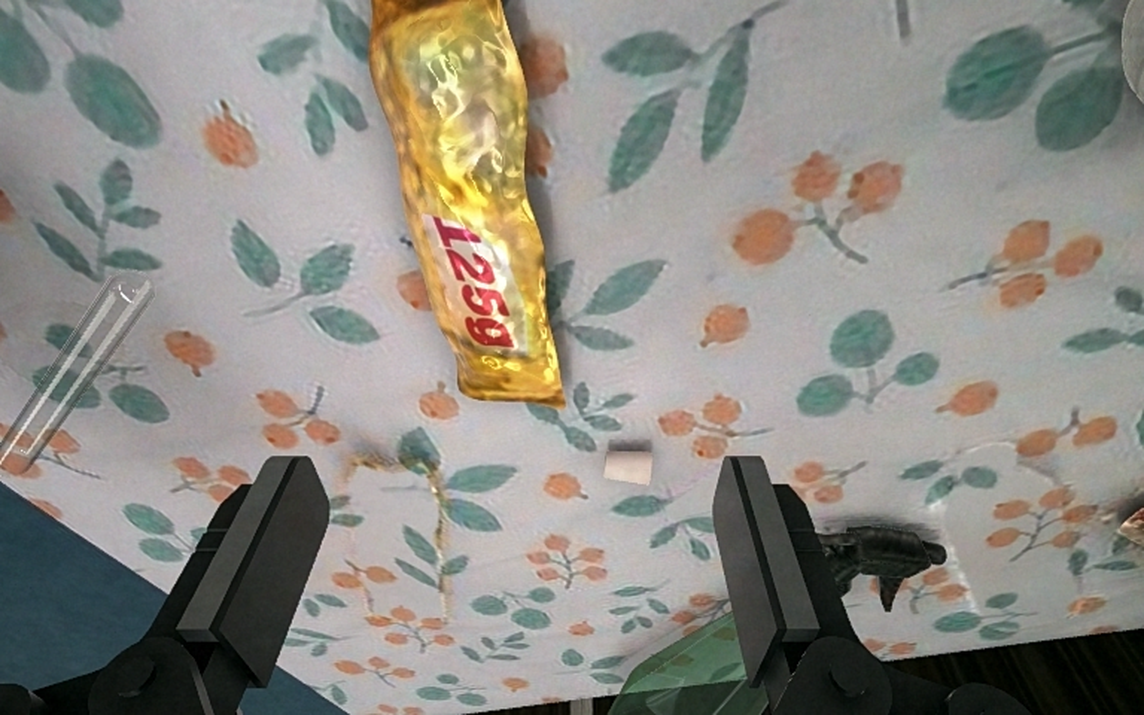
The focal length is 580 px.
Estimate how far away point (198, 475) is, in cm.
38.0
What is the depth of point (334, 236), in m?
0.269
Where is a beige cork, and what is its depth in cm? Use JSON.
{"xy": [627, 471], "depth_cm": 33.7}
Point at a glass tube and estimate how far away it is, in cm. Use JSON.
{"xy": [112, 310], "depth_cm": 27.2}
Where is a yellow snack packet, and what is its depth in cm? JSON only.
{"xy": [487, 301], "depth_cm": 25.1}
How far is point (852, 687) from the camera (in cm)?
8.0
